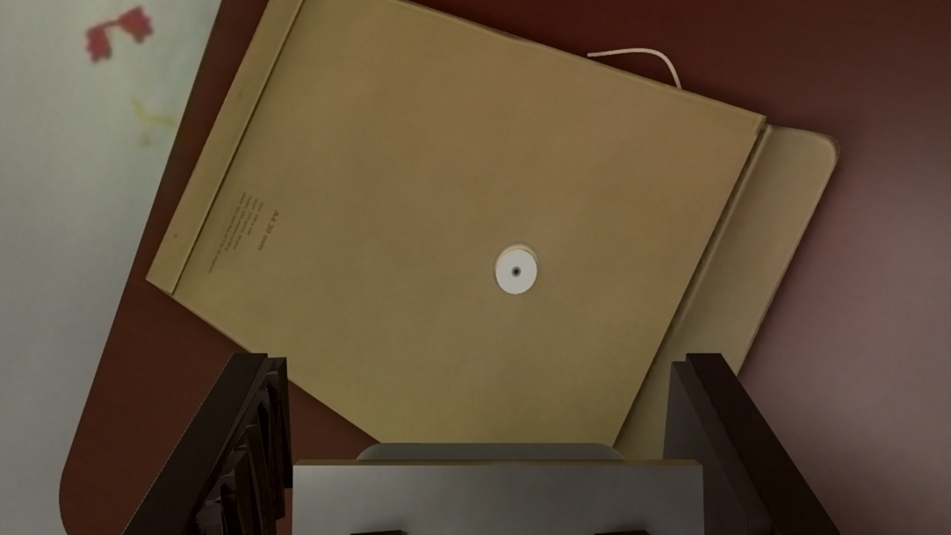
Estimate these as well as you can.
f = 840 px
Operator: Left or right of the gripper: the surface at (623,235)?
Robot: right
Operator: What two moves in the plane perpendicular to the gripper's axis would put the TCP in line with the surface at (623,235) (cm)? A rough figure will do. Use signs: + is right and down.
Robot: [8, 6]
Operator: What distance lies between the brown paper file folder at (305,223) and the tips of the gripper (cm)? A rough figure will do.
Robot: 37
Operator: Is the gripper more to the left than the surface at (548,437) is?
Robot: Yes
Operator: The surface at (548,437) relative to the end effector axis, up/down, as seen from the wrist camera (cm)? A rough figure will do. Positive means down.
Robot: 15
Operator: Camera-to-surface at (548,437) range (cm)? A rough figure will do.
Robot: 42
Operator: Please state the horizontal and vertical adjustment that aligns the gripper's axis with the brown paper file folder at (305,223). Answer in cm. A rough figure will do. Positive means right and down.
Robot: [-10, 8]
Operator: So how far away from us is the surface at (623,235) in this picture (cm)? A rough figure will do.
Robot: 42
